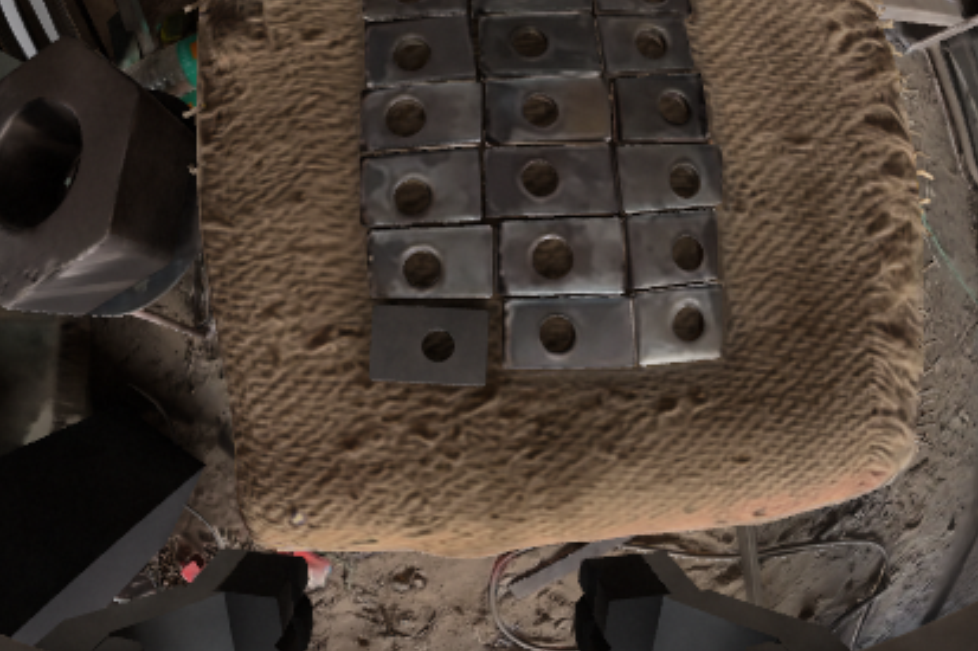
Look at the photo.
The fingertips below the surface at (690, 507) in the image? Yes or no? Yes.
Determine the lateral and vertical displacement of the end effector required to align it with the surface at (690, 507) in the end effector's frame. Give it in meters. 0.089 meters to the right; 0.022 meters down.
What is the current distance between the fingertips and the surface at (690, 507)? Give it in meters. 0.126 meters.
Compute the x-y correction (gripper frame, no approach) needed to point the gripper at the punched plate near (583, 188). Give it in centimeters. 4.5 centimeters to the right; 8.8 centimeters up.
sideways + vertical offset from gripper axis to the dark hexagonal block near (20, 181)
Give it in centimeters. 26.4 centimeters to the left; 13.3 centimeters up.
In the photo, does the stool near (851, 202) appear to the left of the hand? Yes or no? No.
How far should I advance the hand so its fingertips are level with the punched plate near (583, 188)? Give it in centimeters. 8.6 centimeters.
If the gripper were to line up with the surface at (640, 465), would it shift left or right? Right.
